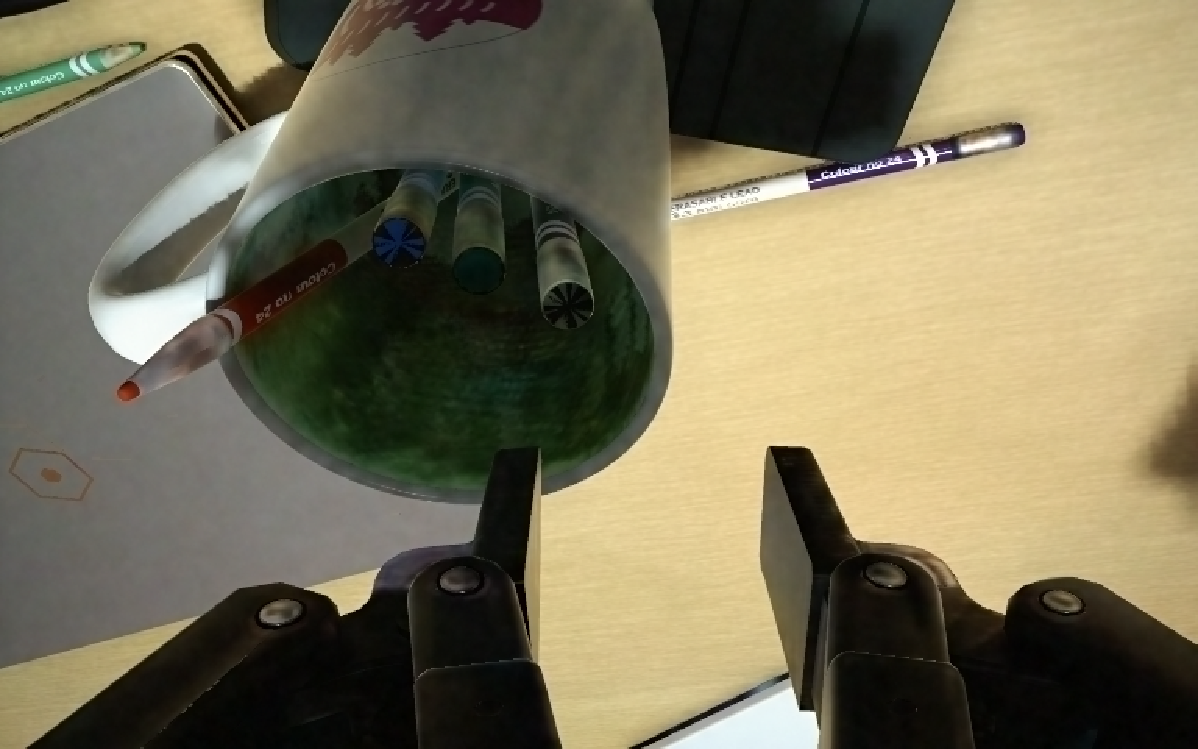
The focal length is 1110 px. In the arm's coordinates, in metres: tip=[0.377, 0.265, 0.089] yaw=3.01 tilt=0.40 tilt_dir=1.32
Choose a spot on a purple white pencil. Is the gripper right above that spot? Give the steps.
Purple white pencil: pixel (746, 192)
Going straight down, the gripper lands at: (655, 340)
Error right in the picture: about 0.030 m
Error up in the picture: about -0.072 m, after correcting for the viewing angle (in raw pixels, the point is above the landing spot)
Picture right, in the arm's axes = (cos(yaw), sin(yaw)) = (cos(3.01), sin(3.01)) = (-0.991, 0.131)
Picture up, in the arm's axes = (-sin(yaw), cos(yaw)) = (-0.131, -0.991)
Move = error right * picture right + error up * picture up = 0.030 * (-0.991, 0.131) + (-0.072) * (-0.131, -0.991) = (-0.020, 0.075) m
Goal = tip + move = (0.377, 0.265) + (-0.020, 0.075) = (0.357, 0.340) m
Distance to move = sqrt((-0.020)^2 + 0.075^2) = 0.078 m
Lined up (within 0.02 m)? 0.078 >= 0.02, so no
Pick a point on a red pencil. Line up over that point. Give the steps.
Red pencil: pixel (200, 348)
Going straight down, the gripper lands at: (655, 340)
Error right in the picture: about -0.076 m
Error up in the picture: about 0.007 m
Picture right, in the arm's axes = (cos(yaw), sin(yaw)) = (cos(3.01), sin(3.01)) = (-0.991, 0.131)
Picture up, in the arm's axes = (-sin(yaw), cos(yaw)) = (-0.131, -0.991)
Move = error right * picture right + error up * picture up = -0.076 * (-0.991, 0.131) + 0.007 * (-0.131, -0.991) = (0.074, -0.017) m
Goal = tip + move = (0.377, 0.265) + (0.074, -0.017) = (0.451, 0.248) m
Distance to move = sqrt(0.074^2 + (-0.017)^2) = 0.076 m
Lined up before the move (within 0.02 m)? 0.076 >= 0.02, so no
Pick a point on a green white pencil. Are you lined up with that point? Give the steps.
Green white pencil: pixel (33, 83)
Going straight down, the gripper lands at: (655, 340)
Error right in the picture: about -0.194 m
Error up in the picture: about -0.040 m, after correcting for the viewing angle (in raw pixels, the point is above the landing spot)
Picture right, in the arm's axes = (cos(yaw), sin(yaw)) = (cos(3.01), sin(3.01)) = (-0.991, 0.131)
Picture up, in the arm's axes = (-sin(yaw), cos(yaw)) = (-0.131, -0.991)
Move = error right * picture right + error up * picture up = -0.194 * (-0.991, 0.131) + (-0.040) * (-0.131, -0.991) = (0.197, 0.014) m
Goal = tip + move = (0.377, 0.265) + (0.197, 0.014) = (0.574, 0.279) m
Distance to move = sqrt(0.197^2 + 0.014^2) = 0.197 m
Lined up (within 0.02 m)? 0.197 >= 0.02, so no
